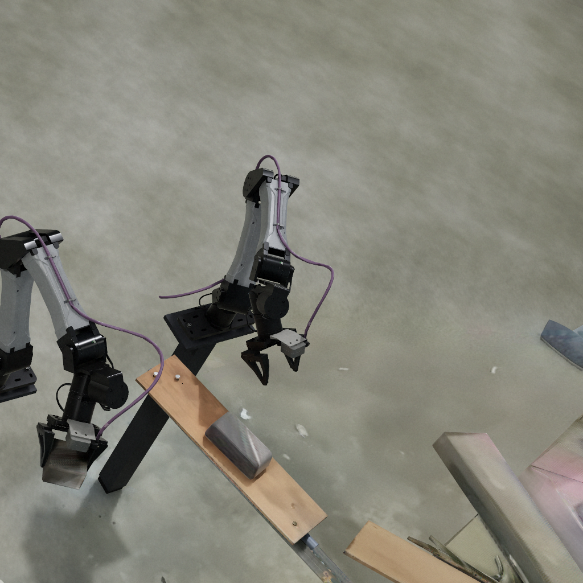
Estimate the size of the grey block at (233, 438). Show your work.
True size ≈ 15.0 cm
Edges: (215, 421), (264, 469)
Apparent size = √((264 - 215)² + (469 - 421)²) = 69 px
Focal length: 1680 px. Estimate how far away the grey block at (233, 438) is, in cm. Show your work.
Depth = focal length × true size / apparent size = 1680 × 15.0 / 69 = 365.2 cm
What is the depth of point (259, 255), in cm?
370.6
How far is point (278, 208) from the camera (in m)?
3.75
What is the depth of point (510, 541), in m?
3.82
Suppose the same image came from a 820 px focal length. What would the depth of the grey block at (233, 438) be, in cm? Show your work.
Depth = focal length × true size / apparent size = 820 × 15.0 / 69 = 178.3 cm
